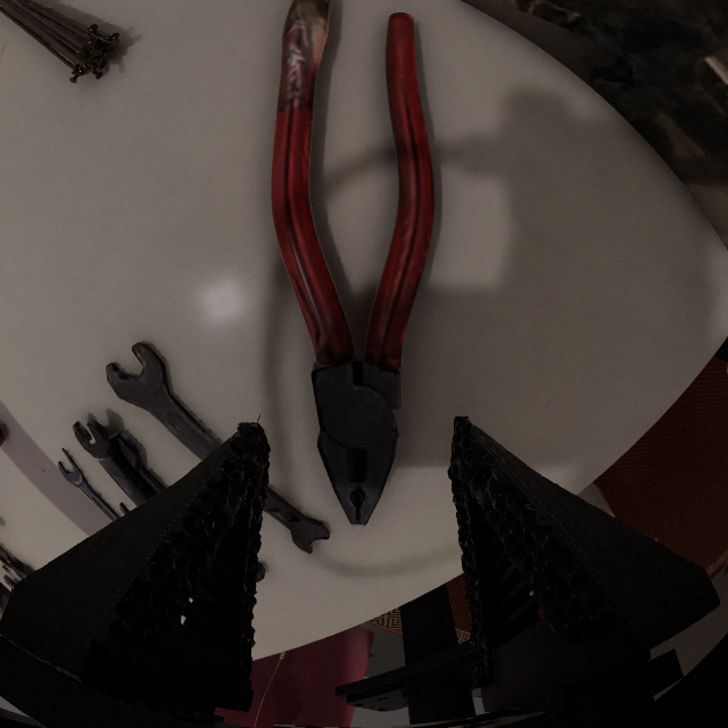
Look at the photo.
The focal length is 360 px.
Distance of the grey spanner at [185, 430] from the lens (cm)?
Depth: 13.9 cm.
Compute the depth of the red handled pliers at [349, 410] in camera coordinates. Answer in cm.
It's about 12.6 cm away.
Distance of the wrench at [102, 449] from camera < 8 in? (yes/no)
Yes
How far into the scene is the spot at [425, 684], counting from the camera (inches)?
Looks like 8.9 in.
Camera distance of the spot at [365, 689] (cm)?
It's about 25.6 cm away.
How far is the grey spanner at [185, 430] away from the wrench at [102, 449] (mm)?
approx 48 mm
